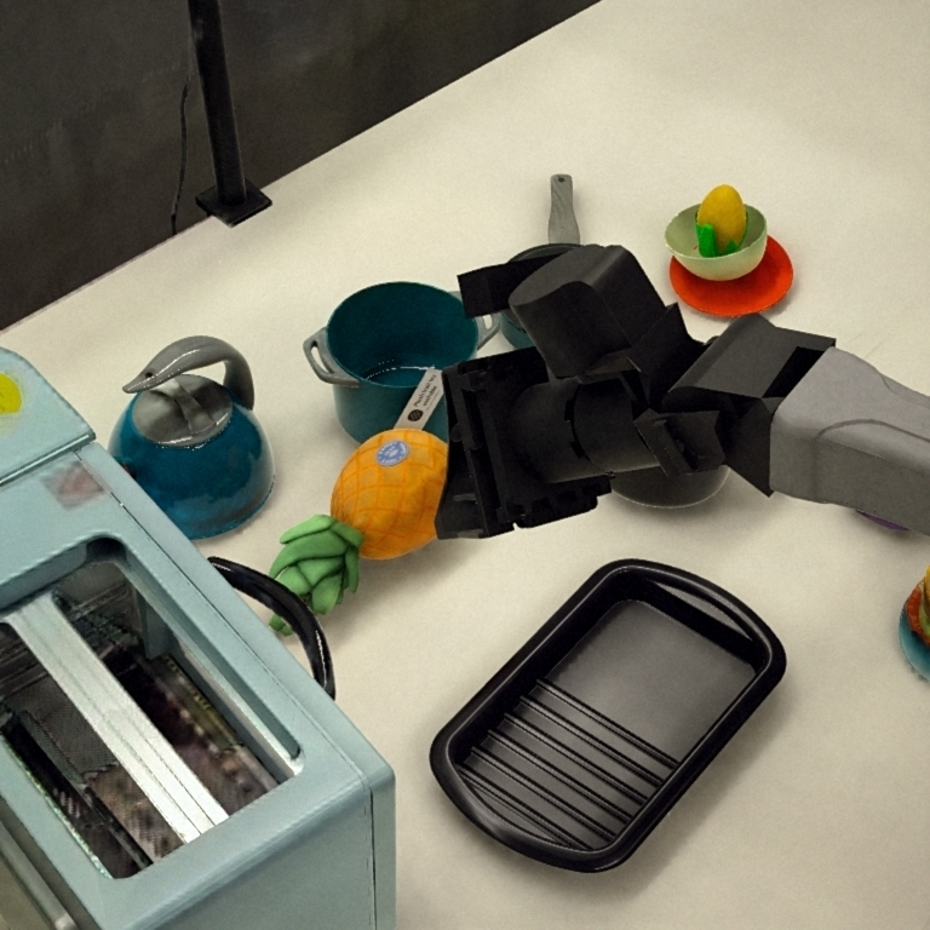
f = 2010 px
the oven tray - width: 0.5 feet
depth reading for the oven tray: 4.4 feet
